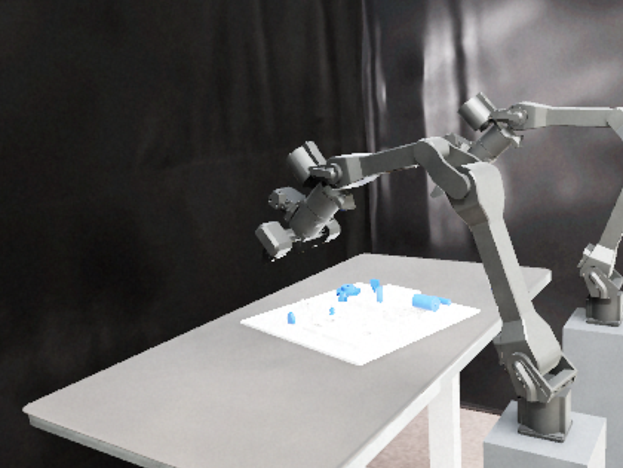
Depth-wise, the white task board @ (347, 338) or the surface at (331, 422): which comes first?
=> The surface at (331, 422).
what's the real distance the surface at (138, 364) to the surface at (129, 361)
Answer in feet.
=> 0.1 feet.
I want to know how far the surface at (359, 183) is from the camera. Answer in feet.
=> 3.6 feet.
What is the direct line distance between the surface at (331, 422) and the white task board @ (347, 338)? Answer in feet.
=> 1.1 feet.
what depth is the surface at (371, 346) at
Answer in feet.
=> 4.1 feet.
